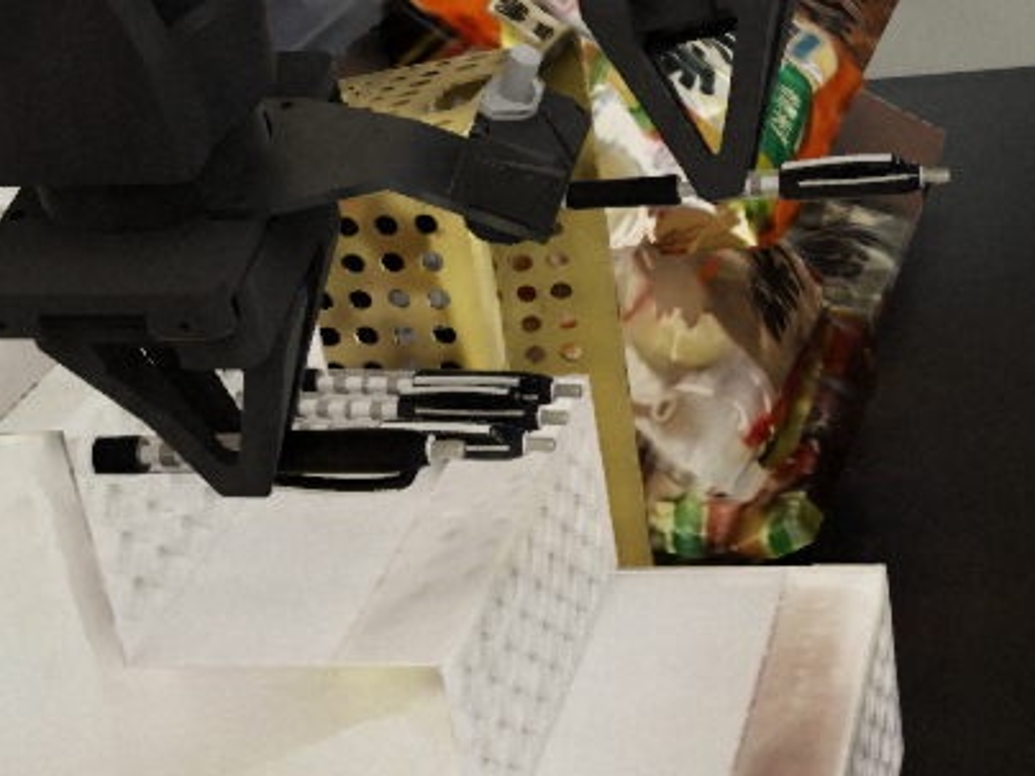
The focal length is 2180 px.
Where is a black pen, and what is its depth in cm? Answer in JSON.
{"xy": [844, 170], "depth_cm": 73.1}
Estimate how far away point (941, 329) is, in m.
1.370
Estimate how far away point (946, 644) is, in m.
1.025
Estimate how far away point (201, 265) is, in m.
0.487
